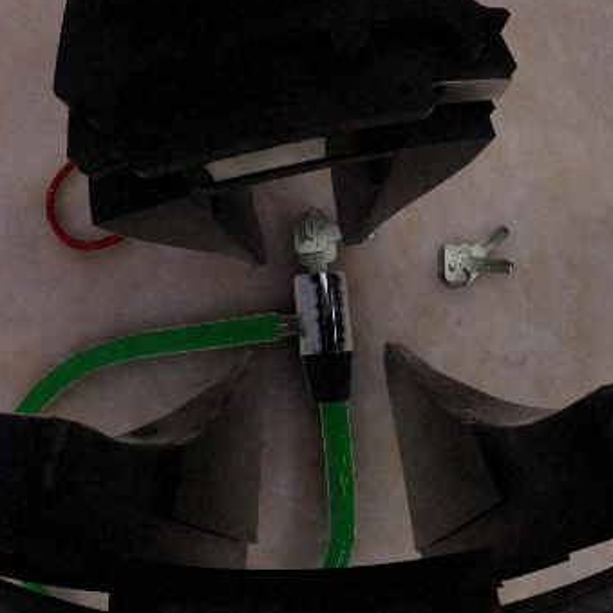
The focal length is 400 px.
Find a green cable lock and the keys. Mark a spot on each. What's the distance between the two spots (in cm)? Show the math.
Green cable lock: at (313, 301), depth ~ 16.4 cm
Keys: at (472, 261), depth ~ 18.2 cm
Gap in the image plane ~ 8.0 cm
Depth gap = 18.2 - 16.4 = 1.8 cm
Straight-line distance = sqrt(gap in the image plane**2 + depth gap**2) = sqrt(8.0**2 + 1.8**2) = 8.2 cm
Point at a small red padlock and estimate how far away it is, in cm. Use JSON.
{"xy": [113, 237], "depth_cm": 19.0}
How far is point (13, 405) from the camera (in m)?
0.188
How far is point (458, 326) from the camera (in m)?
0.182
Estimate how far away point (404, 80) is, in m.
0.056
